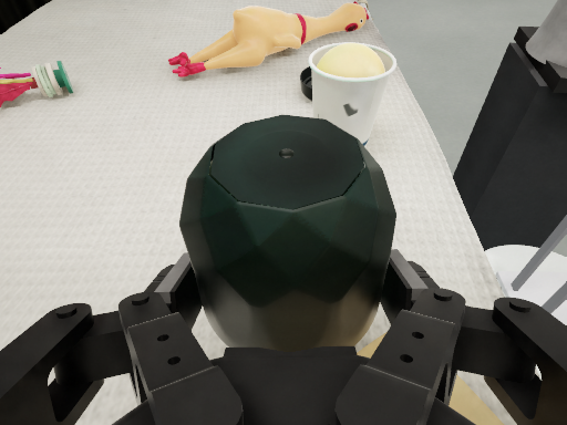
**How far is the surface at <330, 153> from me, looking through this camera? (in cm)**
Its depth is about 10.6 cm.

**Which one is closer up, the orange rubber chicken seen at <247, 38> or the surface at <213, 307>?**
That would be the surface at <213, 307>.

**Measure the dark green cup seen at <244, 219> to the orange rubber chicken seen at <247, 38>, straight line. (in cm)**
Somewhere around 45.1 cm.

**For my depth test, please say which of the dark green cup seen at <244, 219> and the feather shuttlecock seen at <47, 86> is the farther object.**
Farther: the feather shuttlecock

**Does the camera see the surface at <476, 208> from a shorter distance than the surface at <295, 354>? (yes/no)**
no

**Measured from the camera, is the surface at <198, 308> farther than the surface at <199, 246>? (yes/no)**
yes

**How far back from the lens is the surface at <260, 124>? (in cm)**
Close to 11.8 cm.

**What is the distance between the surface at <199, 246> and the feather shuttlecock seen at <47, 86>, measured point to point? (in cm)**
They're about 44.0 cm apart.

